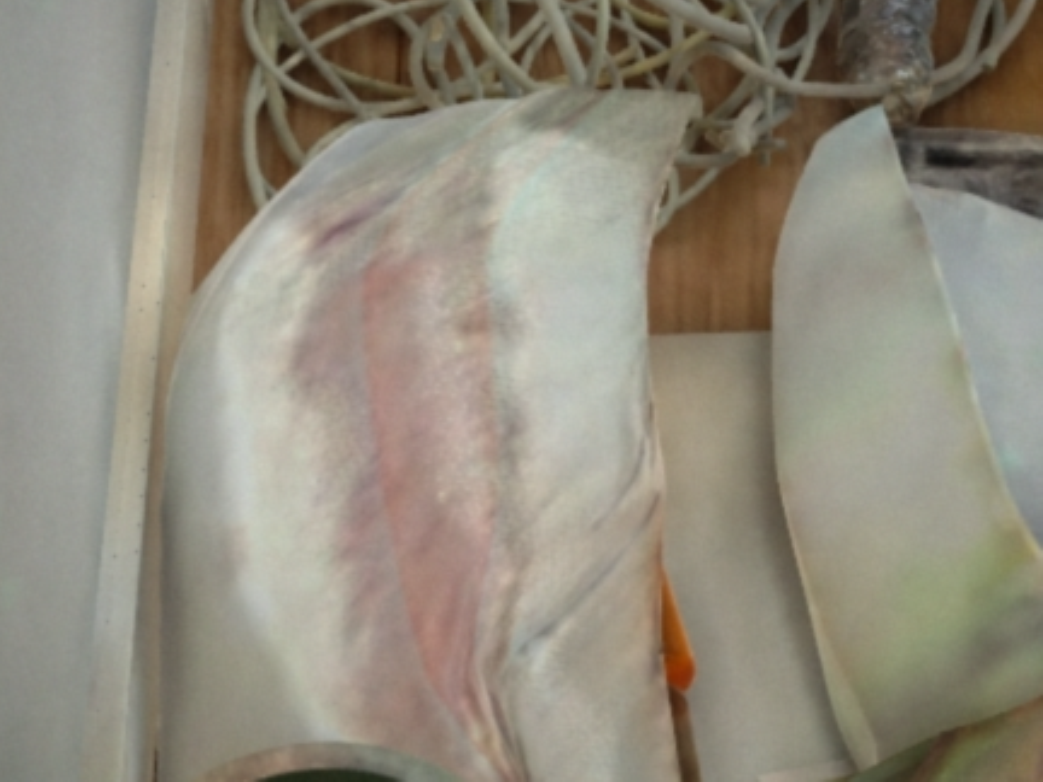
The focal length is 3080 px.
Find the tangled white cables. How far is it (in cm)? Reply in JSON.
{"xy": [764, 112], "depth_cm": 87.3}
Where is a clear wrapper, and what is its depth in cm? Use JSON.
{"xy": [899, 27], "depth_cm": 90.7}
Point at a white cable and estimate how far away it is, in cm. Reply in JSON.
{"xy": [954, 85], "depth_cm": 91.6}
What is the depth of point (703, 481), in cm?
80.4
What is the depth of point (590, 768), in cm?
70.4
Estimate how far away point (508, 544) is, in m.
0.73
